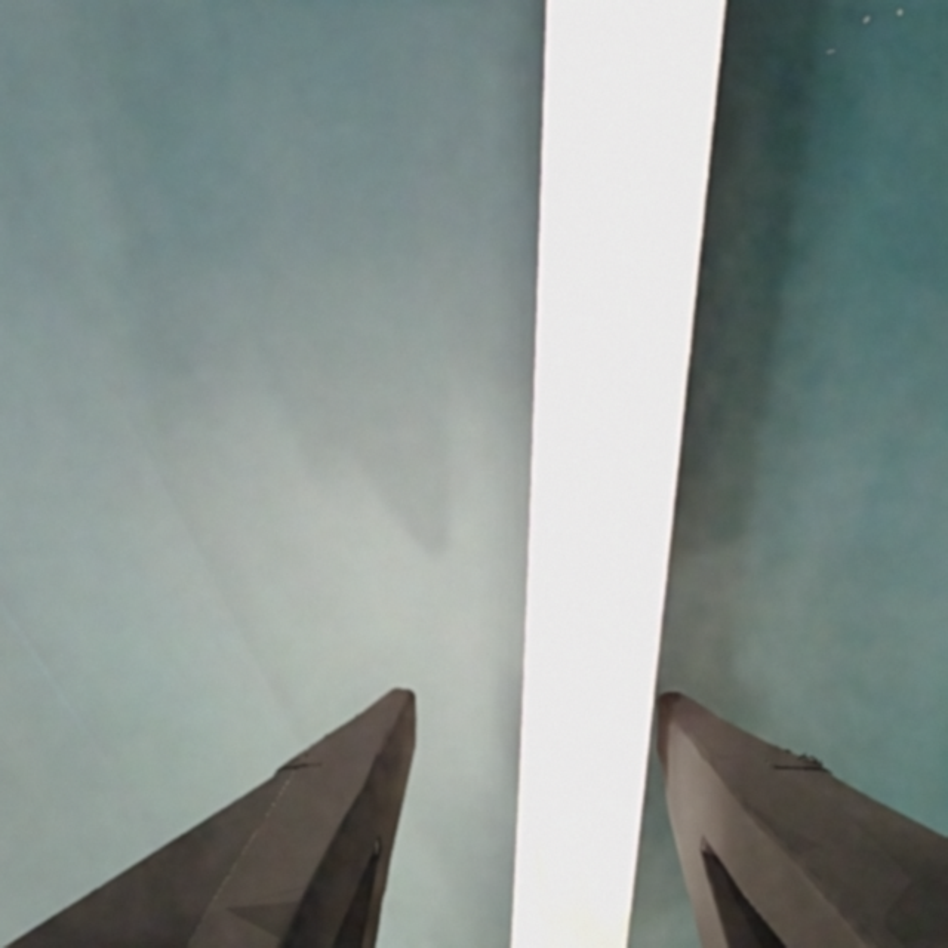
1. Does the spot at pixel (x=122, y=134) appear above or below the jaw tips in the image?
above
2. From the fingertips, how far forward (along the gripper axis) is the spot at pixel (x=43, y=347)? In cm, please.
~3.5 centimetres
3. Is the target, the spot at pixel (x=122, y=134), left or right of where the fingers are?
left
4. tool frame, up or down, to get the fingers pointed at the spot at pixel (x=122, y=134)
up
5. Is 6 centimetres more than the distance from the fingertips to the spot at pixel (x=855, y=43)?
no
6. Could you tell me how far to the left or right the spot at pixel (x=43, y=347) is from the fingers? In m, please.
0.080 metres left
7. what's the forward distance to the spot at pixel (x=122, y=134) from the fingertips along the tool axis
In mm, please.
~35 millimetres
